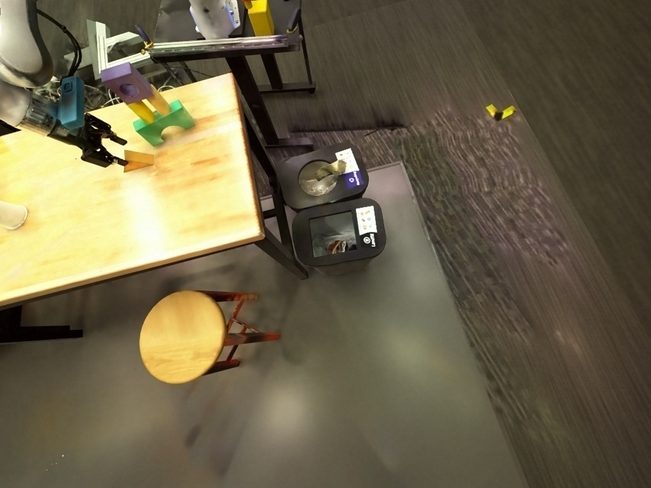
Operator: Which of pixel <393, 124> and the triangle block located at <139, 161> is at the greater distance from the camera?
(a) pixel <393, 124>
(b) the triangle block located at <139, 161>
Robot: (a)
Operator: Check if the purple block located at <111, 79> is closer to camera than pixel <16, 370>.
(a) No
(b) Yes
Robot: (b)
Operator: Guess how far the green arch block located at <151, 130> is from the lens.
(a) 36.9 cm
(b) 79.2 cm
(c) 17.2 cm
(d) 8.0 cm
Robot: (b)
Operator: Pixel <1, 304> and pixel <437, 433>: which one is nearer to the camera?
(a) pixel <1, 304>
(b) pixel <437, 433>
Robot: (a)
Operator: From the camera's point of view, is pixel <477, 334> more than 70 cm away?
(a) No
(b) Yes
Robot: (b)
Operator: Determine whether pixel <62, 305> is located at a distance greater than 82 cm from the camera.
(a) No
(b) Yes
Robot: (b)
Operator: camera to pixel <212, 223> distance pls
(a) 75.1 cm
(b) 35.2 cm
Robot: (a)
